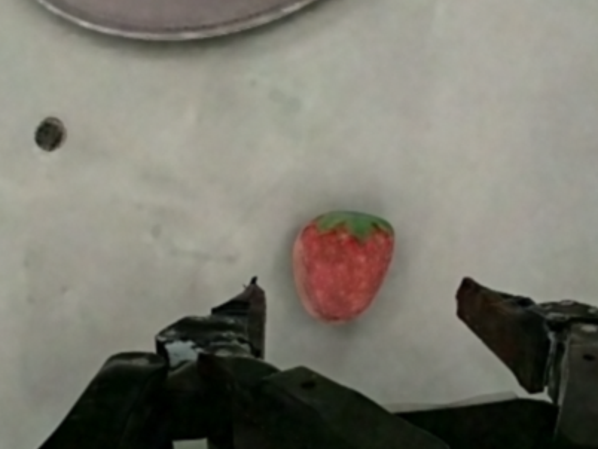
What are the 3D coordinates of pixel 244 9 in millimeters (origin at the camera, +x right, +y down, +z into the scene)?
(-29, -116, 234)

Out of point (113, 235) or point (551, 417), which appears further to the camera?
point (113, 235)

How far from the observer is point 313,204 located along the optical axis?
0.842 feet

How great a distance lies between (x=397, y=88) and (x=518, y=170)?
0.288 feet

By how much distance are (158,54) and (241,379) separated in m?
0.209

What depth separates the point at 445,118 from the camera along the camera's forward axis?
0.251 metres

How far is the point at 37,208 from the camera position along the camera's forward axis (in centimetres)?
25.2

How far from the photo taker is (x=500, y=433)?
0.234 ft

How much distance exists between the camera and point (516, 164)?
0.257m

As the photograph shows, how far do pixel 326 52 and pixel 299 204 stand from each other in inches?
3.33

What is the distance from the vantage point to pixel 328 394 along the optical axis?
0.073 m

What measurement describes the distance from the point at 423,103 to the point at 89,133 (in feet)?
0.620

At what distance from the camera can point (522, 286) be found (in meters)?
0.269

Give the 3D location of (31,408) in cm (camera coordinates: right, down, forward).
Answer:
(-18.3, 13.0, 27.3)

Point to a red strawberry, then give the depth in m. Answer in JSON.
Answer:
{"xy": [335, 257], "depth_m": 0.214}

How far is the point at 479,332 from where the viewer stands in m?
0.161

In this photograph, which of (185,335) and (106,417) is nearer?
(106,417)

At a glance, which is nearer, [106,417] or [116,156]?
[106,417]
